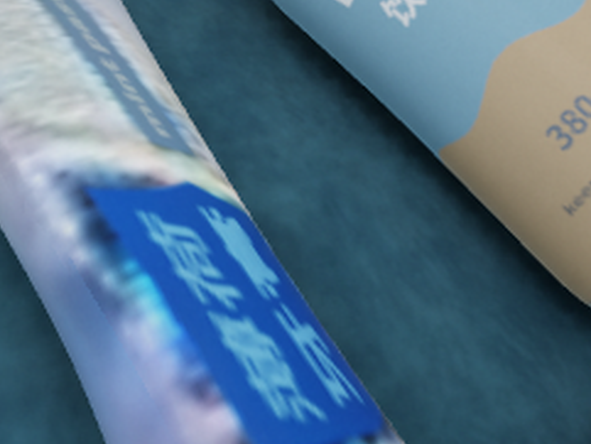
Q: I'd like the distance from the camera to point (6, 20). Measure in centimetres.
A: 15.5
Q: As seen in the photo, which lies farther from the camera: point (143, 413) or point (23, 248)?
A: point (23, 248)
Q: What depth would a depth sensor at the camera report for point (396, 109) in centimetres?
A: 16.8
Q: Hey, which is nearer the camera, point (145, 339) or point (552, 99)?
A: point (145, 339)
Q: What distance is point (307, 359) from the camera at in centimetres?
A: 10.0
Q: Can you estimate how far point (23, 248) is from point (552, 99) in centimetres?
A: 10.1
